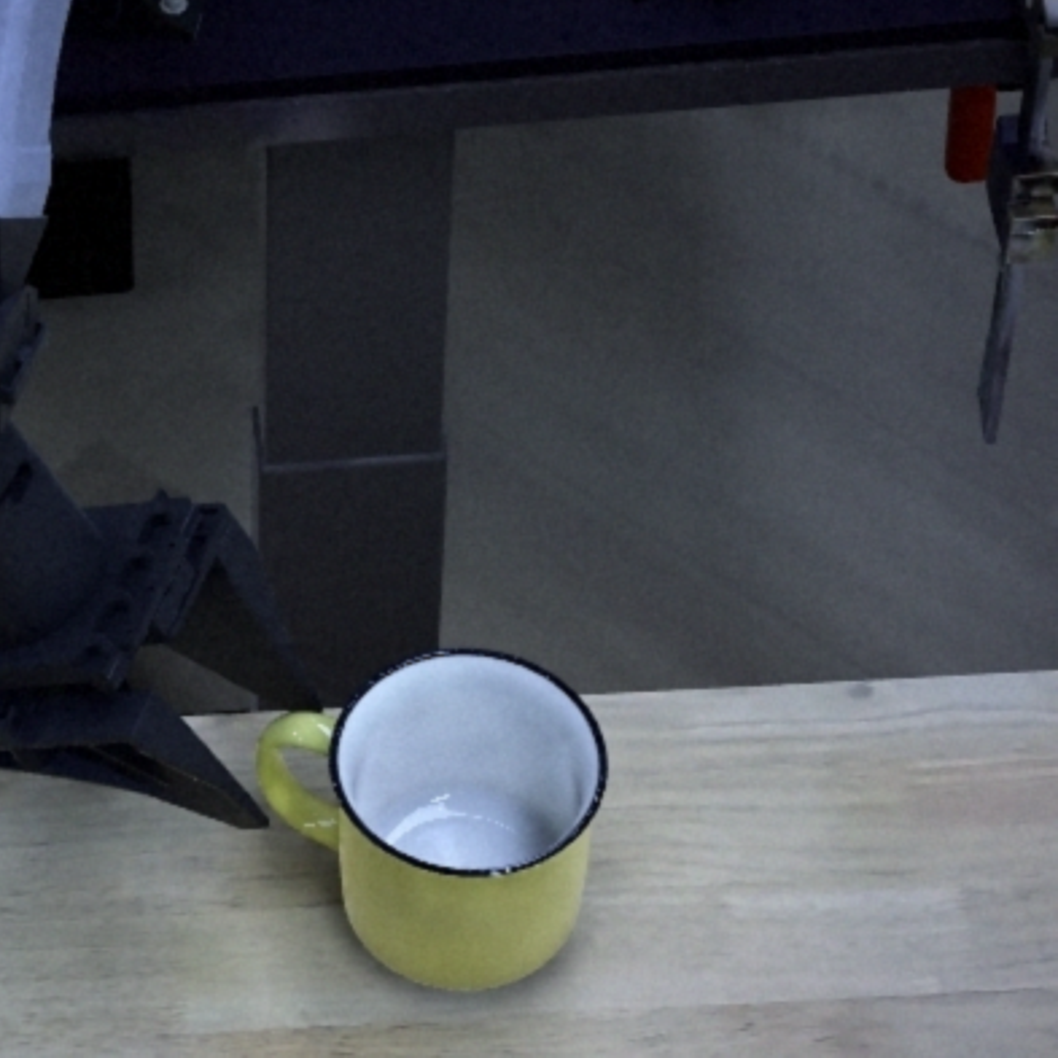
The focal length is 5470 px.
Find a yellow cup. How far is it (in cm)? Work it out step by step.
Position in the image: (518, 776)
Endpoints: (385, 667), (535, 968)
Apparent size = √((535 - 385)² + (968 - 667)²) = 336 px
Actual size ≈ 11.8 cm
Distance from the camera = focal length · actual size / apparent size = 5470 · 11.8 / 336 = 192.1 cm
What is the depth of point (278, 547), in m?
2.402
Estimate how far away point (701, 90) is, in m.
2.095
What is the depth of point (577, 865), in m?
1.891
